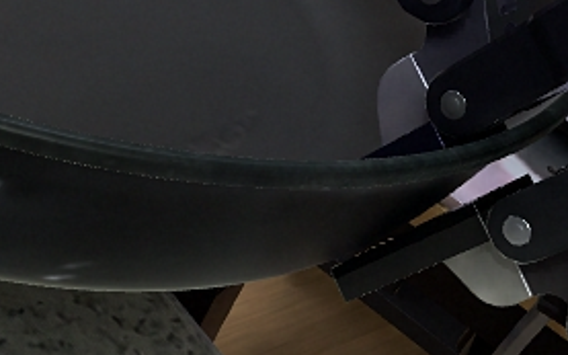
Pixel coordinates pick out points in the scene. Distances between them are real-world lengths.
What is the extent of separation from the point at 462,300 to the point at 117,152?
1.593ft

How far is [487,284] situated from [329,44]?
12.8 centimetres

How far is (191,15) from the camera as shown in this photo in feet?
1.077

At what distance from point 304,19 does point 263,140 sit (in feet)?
0.211

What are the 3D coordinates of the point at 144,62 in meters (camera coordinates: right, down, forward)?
(-0.033, -0.027, 0.302)

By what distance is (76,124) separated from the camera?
0.273 m

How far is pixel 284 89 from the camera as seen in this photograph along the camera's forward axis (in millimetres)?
318

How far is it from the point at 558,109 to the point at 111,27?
11.7cm

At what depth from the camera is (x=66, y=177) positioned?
184mm

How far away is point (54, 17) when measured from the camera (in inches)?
11.89

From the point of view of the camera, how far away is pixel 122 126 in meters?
0.279

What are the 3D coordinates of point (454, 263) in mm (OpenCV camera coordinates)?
(30, 15, 233)

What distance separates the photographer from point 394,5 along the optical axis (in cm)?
35.3

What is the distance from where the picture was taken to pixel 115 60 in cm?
29.8

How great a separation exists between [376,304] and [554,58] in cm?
150.9

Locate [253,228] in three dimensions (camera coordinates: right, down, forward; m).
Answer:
(-0.005, 0.008, 0.208)

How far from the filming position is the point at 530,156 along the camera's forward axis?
651 mm

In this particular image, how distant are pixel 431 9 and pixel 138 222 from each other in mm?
61
